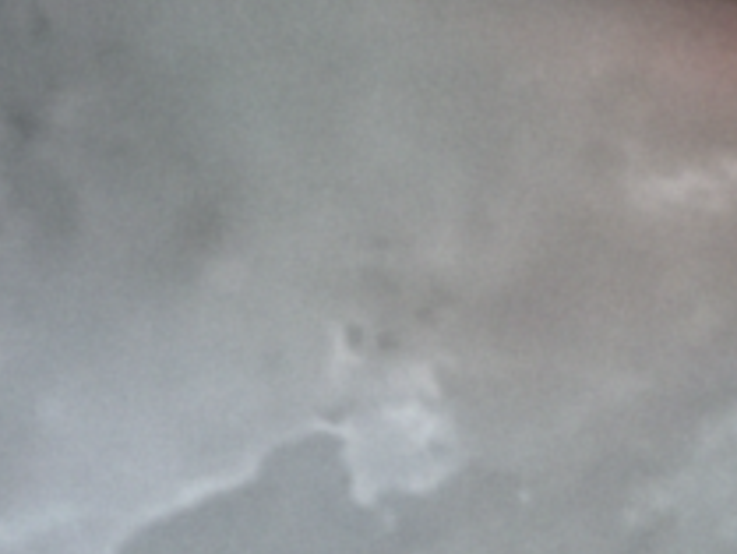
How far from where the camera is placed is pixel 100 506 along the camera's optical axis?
0.221 meters

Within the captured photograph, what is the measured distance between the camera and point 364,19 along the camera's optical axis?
0.207 meters

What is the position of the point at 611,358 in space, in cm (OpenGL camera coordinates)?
(4.9, -1.6, -21.0)

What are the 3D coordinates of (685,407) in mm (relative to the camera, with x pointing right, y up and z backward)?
(64, -26, -210)

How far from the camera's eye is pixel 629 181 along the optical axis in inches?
8.13

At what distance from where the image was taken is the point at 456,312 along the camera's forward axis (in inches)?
8.32

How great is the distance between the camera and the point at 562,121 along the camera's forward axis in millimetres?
206

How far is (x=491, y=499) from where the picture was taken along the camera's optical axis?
0.215 meters

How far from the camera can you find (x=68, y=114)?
21.3 centimetres

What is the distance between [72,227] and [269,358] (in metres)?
0.047

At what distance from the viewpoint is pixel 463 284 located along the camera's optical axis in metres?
0.211

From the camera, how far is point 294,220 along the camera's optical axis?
212 mm

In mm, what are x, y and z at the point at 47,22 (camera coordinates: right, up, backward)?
(-61, 49, -212)
